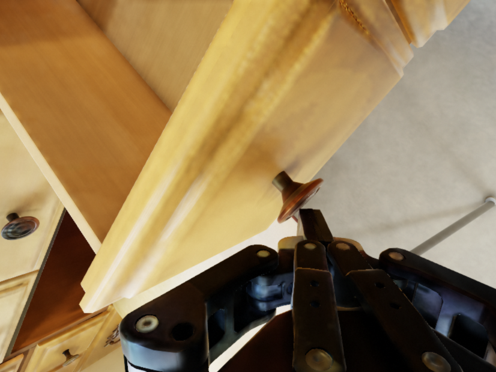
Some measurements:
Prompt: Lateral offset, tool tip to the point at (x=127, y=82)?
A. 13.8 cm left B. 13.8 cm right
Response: A

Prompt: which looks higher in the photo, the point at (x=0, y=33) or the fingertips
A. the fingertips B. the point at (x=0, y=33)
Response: B

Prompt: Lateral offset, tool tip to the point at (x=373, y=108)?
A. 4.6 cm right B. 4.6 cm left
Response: A

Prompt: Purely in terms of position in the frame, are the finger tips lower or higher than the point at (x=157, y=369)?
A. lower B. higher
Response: B

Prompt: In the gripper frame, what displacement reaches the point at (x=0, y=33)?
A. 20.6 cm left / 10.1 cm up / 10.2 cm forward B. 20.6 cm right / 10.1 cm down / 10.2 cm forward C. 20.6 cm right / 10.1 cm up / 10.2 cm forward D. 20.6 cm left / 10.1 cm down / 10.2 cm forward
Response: A

